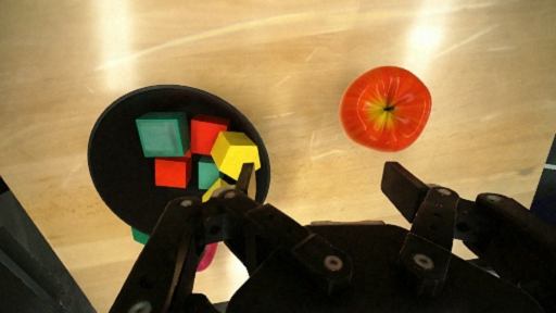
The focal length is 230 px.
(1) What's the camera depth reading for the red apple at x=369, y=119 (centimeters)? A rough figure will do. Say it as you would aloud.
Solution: twenty centimetres
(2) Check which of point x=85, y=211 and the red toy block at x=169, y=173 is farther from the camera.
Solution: point x=85, y=211
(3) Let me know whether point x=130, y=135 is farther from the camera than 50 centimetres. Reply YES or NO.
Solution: NO
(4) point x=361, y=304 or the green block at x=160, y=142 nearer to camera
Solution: point x=361, y=304
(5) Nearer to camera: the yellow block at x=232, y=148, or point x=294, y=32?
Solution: the yellow block at x=232, y=148
